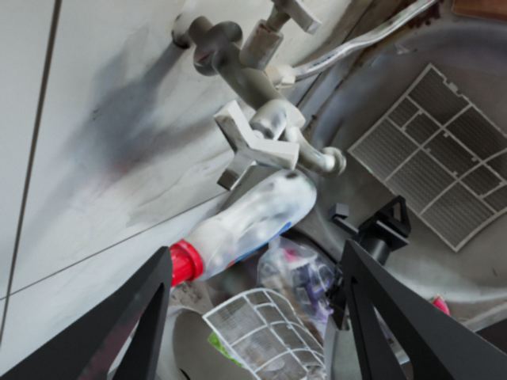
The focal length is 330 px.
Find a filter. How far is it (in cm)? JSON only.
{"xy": [408, 153], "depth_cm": 68.1}
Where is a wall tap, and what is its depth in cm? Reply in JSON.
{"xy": [223, 57], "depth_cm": 25.9}
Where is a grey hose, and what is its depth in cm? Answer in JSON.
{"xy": [421, 5], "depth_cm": 38.8}
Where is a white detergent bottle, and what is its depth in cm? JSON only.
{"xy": [292, 192], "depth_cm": 60.1}
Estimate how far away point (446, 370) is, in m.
0.07
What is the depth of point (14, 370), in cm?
7.5
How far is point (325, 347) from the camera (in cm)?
58.3
